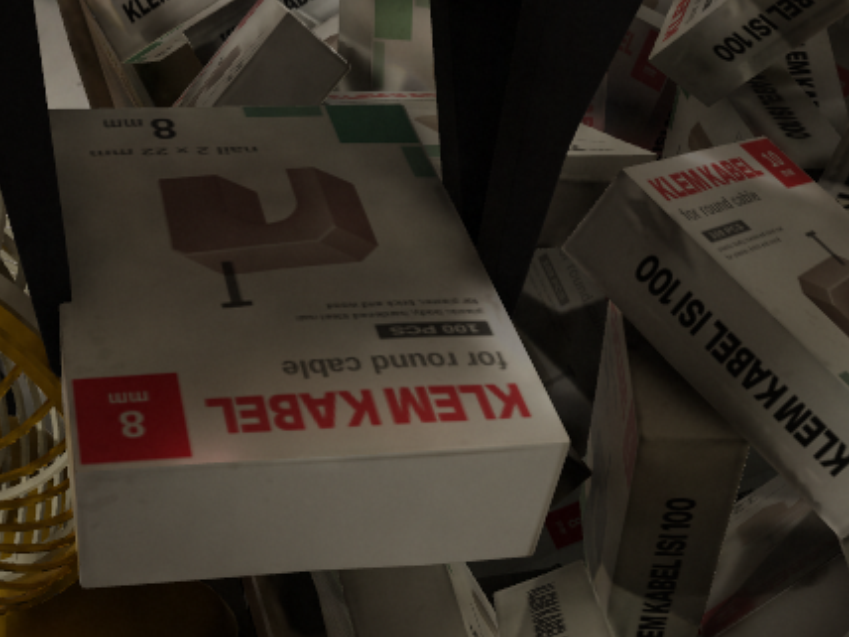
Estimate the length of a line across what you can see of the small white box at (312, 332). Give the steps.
Physical size ≈ 6.5 cm
Edge pixels: (61, 349), (509, 319)
Size in the image = √((509 - 61)² + (349 - 319)²) = 449 px
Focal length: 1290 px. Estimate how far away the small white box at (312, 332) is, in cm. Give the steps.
Depth = focal length · physical size / size in the image = 1290 · 6.5 / 449 = 18.7 cm
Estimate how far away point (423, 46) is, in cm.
40.6
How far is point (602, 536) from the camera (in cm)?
33.7
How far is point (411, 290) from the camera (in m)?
0.192
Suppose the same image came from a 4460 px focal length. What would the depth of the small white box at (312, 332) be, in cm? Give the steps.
Depth = focal length · physical size / size in the image = 4460 · 6.5 / 449 = 64.6 cm
